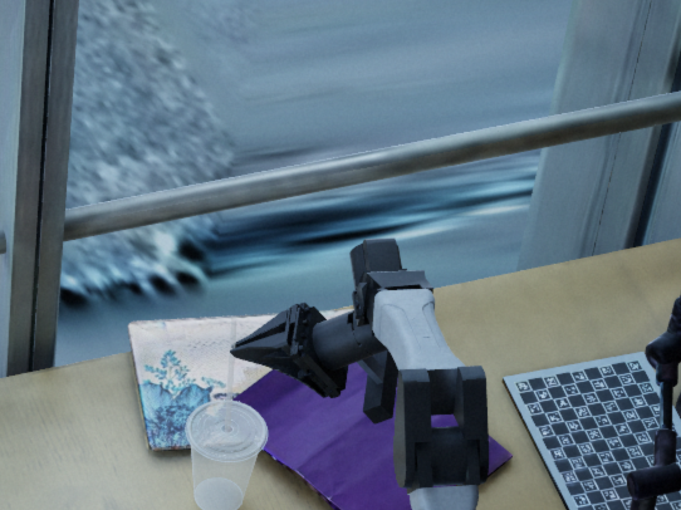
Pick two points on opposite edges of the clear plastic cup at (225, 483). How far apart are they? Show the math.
Physical size ≈ 6.5 cm
Edge pixels: (193, 479), (247, 486)
Size in the image = √((247 - 193)² + (486 - 479)²) = 54 px
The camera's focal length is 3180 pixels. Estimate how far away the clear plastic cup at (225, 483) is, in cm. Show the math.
Distance = focal length · physical size / size in the image = 3180 · 6.5 / 54 = 382.8 cm
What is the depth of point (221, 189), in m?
3.985
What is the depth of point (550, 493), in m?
3.920
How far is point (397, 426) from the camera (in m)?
3.351
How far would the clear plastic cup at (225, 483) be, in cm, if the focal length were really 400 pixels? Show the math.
Distance = focal length · physical size / size in the image = 400 · 6.5 / 54 = 48.1 cm
